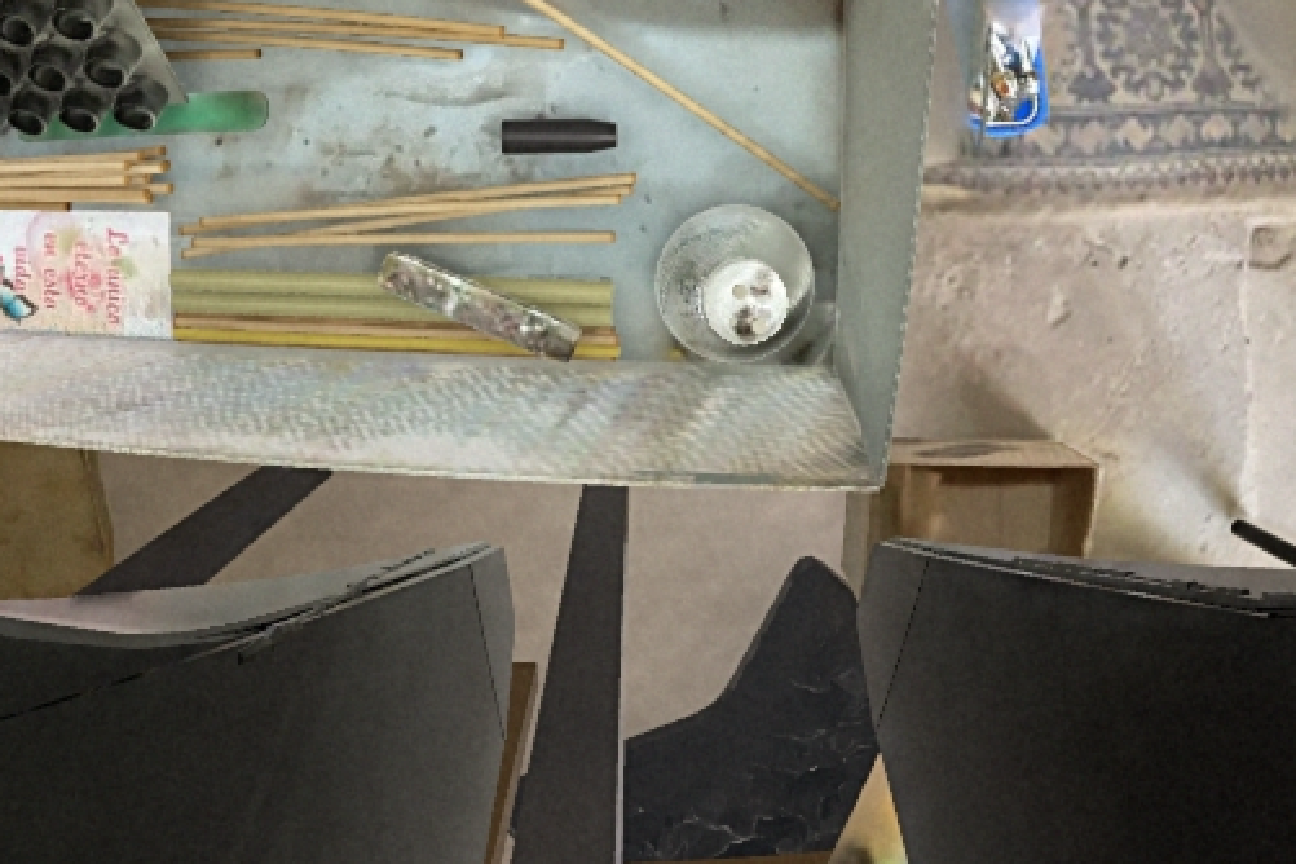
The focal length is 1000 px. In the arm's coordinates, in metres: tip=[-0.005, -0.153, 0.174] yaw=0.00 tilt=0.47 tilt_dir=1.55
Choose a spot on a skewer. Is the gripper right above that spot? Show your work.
Skewer: pixel (391, 29)
Going straight down, the gripper lands at: (653, 316)
Gap right in the image ≈ -0.079 m
Gap up in the image ≈ 0.088 m
Image right, in the arm's axes = (cos(yaw), sin(yaw)) = (cos(0.00), sin(0.00)) = (1.000, 0.000)
Image up, in the arm's axes = (-sin(yaw), cos(yaw)) = (0.000, 1.000)
Move = gap right * image right + gap up * image up = -0.079 * (1.000, 0.000) + 0.088 * (0.000, 1.000) = (-0.079, 0.088) m
Target = tip + move = (-0.005, -0.153) + (-0.079, 0.088) = (-0.084, -0.065) m
Length of the move = sqrt((-0.079)^2 + 0.088^2) = 0.118 m
Lined up (within 0.02 m)? 0.118 >= 0.02, so no
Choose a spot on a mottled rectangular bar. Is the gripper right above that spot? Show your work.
Mottled rectangular bar: pixel (495, 319)
Going straight down, the gripper lands at: (653, 316)
Gap right in the image ≈ -0.046 m
Gap up in the image ≈ 0.001 m
Image right, in the arm's axes = (cos(yaw), sin(yaw)) = (cos(0.00), sin(0.00)) = (1.000, 0.000)
Image up, in the arm's axes = (-sin(yaw), cos(yaw)) = (0.000, 1.000)
Move = gap right * image right + gap up * image up = -0.046 * (1.000, 0.000) + 0.001 * (0.000, 1.000) = (-0.046, 0.001) m
Target = tip + move = (-0.005, -0.153) + (-0.046, 0.001) = (-0.051, -0.152) m
Length of the move = sqrt((-0.046)^2 + 0.001^2) = 0.046 m
Lined up (within 0.02 m)? 0.046 >= 0.02, so no
